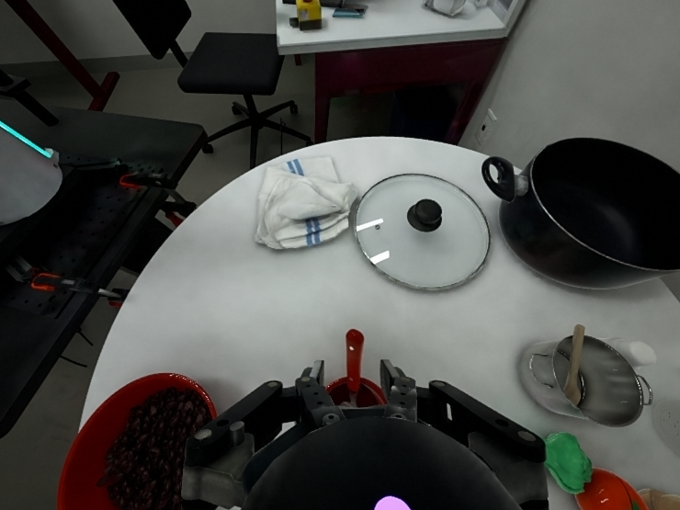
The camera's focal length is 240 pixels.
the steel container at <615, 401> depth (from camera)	0.285 m
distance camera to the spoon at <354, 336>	0.209 m
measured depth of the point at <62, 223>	0.425 m
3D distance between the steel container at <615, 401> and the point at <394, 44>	1.012 m
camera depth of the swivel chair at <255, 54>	1.209 m
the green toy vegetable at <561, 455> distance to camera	0.263 m
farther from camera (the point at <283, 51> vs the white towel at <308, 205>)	the point at <283, 51>
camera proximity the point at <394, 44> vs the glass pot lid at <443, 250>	the glass pot lid at <443, 250>
